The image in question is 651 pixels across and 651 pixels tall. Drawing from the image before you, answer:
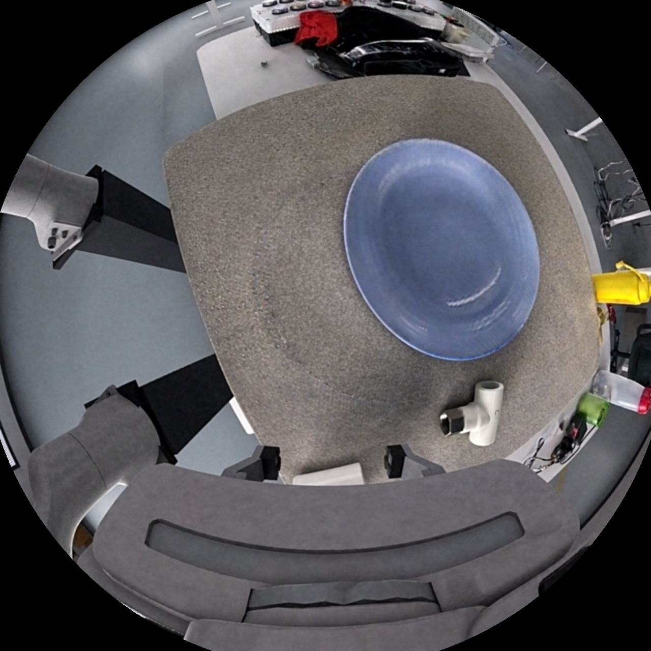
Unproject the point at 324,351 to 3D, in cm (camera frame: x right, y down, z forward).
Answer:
(-0.1, 2.1, 19.5)

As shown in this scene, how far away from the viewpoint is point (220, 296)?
19.1 cm

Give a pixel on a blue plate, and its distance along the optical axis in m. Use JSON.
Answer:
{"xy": [470, 270], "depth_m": 0.186}

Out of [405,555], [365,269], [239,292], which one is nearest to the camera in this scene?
[405,555]

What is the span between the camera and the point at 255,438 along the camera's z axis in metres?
1.007

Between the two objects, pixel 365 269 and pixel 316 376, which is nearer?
pixel 365 269

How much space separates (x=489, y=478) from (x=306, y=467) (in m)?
0.173

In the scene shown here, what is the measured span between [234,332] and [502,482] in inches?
8.39

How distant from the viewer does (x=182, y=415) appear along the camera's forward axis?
0.399 metres

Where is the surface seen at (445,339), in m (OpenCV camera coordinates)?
(0.097, 0.011, 0.176)

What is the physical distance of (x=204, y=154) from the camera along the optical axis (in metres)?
0.179

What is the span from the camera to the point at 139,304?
957mm

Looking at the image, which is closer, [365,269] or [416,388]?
[365,269]

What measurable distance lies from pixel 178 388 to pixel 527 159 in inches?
28.41

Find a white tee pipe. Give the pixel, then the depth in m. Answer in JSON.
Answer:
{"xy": [480, 417], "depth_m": 0.173}

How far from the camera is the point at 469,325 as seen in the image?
0.183 metres

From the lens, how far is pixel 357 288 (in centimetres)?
19.1

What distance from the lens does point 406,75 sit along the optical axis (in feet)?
0.557

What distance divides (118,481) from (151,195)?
1.339 m

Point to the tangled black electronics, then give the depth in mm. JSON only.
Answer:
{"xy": [561, 449], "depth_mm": 247}
